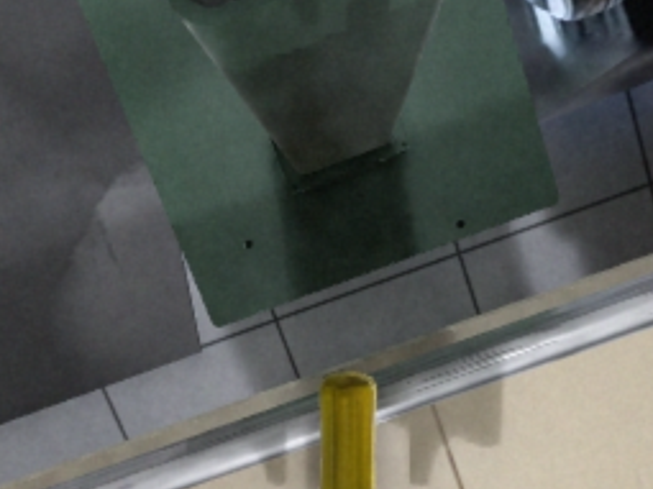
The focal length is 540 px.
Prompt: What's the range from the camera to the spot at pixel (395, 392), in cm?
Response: 21.6 cm

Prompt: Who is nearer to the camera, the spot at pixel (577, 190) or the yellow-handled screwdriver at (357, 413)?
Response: the yellow-handled screwdriver at (357, 413)

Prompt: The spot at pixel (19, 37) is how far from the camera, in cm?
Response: 115.6 cm

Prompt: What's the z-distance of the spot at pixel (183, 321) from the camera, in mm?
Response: 1138 mm

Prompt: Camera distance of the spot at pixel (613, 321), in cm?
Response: 21.2 cm

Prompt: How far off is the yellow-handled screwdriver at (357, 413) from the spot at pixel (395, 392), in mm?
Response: 29 mm

